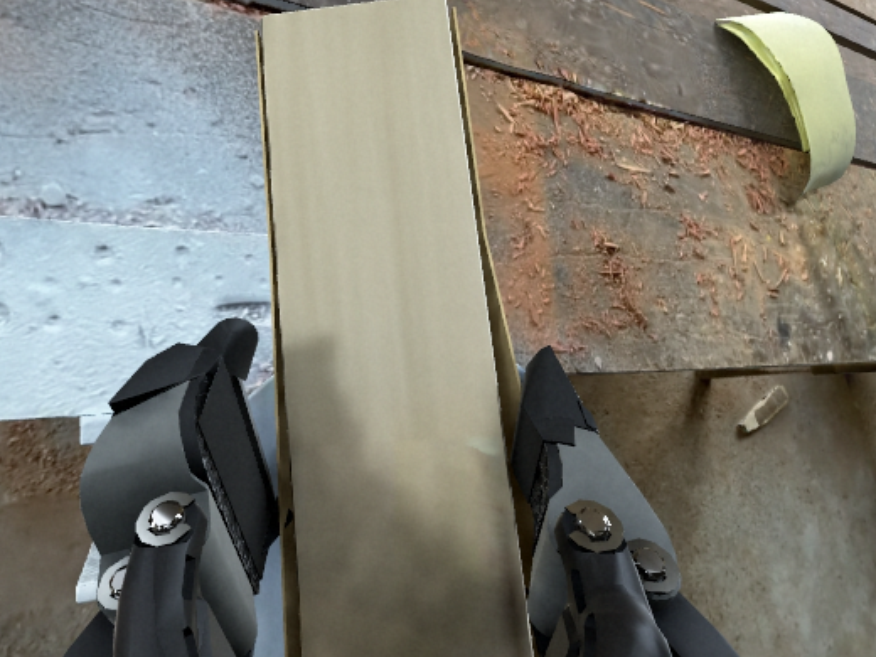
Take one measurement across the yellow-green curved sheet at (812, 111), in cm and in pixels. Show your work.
Real size: about 19.9 cm
Endpoints: (766, 13), (842, 174)
Size in the image = sqrt((842 - 766)^2 + (174 - 13)^2) = 178 px
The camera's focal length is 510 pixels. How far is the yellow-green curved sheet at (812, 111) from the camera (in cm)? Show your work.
Distance from the camera = focal length * real size / size in the image = 510 * 19.9 / 178 = 57.0 cm
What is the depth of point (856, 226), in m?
0.592
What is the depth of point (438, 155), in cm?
12.7
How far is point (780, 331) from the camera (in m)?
0.501
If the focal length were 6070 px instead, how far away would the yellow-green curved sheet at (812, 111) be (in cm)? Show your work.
Distance from the camera = focal length * real size / size in the image = 6070 * 19.9 / 178 = 678.6 cm
